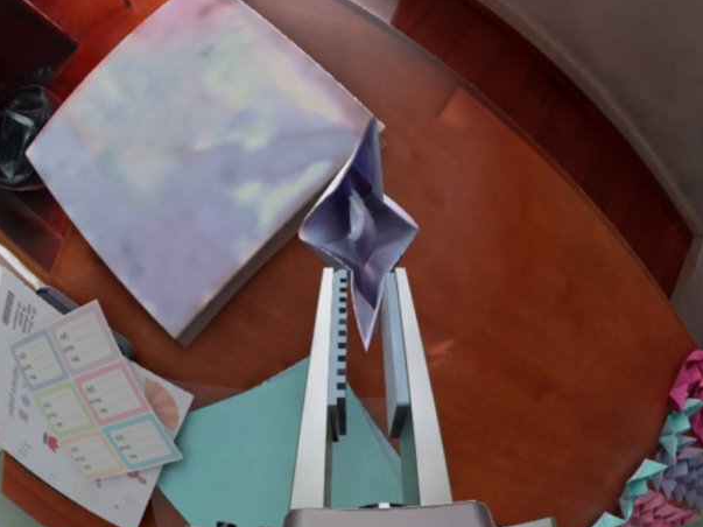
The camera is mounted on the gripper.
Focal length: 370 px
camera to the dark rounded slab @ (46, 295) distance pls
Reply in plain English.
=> From the viewpoint of this photo, the dark rounded slab @ (46, 295) is 16.7 centimeters away.
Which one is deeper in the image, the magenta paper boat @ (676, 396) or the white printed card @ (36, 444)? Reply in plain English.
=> Of the white printed card @ (36, 444) and the magenta paper boat @ (676, 396), the more remote from the camera is the magenta paper boat.
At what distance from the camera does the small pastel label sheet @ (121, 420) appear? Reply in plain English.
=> The distance from the camera to the small pastel label sheet @ (121, 420) is 17.7 centimeters.
